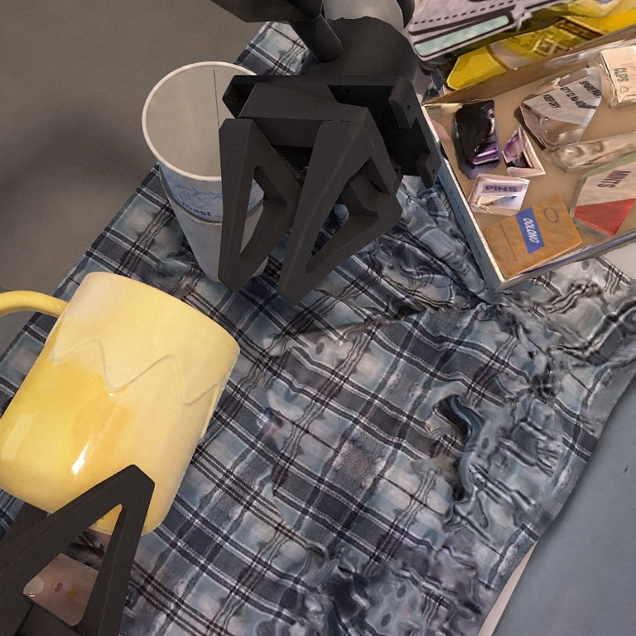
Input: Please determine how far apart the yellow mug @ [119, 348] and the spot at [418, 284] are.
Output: 16.3 inches.
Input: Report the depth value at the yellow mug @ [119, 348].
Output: 10.8 inches.
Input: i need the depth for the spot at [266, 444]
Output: 23.3 inches.
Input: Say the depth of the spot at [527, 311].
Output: 23.7 inches.
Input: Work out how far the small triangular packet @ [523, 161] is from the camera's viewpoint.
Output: 25.0 inches.
